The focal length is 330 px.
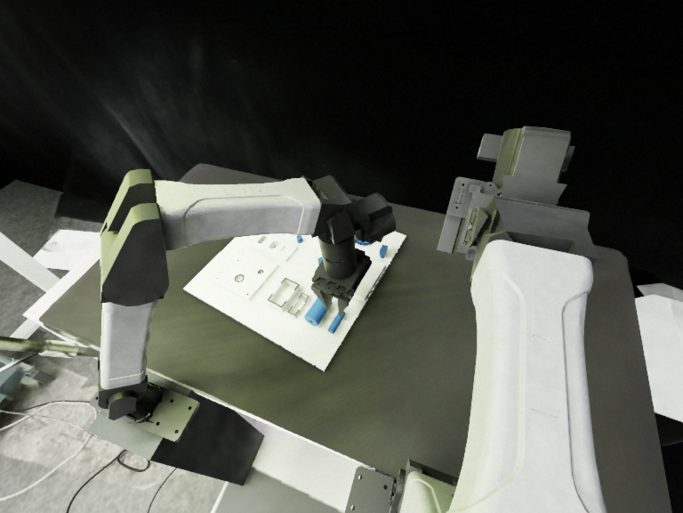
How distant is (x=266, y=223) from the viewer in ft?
1.322

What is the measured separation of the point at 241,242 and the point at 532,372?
755 mm

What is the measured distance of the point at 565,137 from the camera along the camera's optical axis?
27.3 cm

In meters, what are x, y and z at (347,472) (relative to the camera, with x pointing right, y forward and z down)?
(0.015, 0.984, 0.646)

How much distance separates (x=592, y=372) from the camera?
59.8 cm

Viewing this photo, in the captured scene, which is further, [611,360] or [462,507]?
[611,360]

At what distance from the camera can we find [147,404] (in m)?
0.568

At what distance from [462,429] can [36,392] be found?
73.73 inches

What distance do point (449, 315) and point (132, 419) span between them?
2.039 ft

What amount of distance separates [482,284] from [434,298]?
491 mm

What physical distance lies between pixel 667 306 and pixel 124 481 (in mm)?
1981

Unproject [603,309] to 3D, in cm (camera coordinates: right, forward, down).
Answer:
(53.1, 67.4, 10.8)

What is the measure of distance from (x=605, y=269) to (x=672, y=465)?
105.6 centimetres

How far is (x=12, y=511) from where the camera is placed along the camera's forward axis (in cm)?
120.9

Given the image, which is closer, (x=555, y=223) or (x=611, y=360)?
(x=555, y=223)

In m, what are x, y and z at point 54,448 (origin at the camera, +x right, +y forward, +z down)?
(-1.176, 1.334, 0.785)

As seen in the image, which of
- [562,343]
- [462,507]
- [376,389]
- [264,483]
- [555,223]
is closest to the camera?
[462,507]

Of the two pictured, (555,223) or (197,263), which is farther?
(197,263)

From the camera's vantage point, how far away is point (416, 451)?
0.535 m

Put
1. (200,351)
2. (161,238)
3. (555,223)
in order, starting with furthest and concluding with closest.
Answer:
(200,351)
(161,238)
(555,223)

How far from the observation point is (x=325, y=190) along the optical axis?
0.443 meters

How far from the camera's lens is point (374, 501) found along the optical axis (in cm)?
49.3

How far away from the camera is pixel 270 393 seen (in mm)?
604
